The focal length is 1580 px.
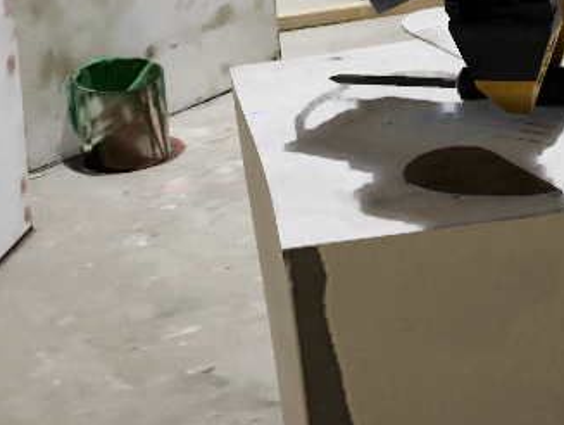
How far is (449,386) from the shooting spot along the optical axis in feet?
2.753

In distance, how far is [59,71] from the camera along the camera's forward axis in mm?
1771

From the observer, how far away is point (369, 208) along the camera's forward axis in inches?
32.84

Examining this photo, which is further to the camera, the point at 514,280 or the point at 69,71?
the point at 69,71

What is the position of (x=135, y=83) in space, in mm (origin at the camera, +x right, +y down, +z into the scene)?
(-169, -148, 1814)

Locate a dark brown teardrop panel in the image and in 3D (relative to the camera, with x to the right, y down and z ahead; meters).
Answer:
(471, 177), at (0.102, -0.019, 0.849)

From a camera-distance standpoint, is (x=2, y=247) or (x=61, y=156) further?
(x=61, y=156)

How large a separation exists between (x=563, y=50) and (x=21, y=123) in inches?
30.11

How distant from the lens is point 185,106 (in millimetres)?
1904

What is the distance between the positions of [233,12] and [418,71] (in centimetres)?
92.6

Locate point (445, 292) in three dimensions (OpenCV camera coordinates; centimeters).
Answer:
(8.4, 4.1, 81.7)

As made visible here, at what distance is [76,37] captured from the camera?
69.92 inches

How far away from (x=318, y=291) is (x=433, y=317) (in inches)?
2.45

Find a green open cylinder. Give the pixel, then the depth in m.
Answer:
[128,85], 1.816 m

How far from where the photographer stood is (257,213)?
1.018 m

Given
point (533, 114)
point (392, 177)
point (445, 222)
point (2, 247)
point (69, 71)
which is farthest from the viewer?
point (69, 71)

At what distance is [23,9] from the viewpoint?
1722mm

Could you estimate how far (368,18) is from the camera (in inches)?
84.76

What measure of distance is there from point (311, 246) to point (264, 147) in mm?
141
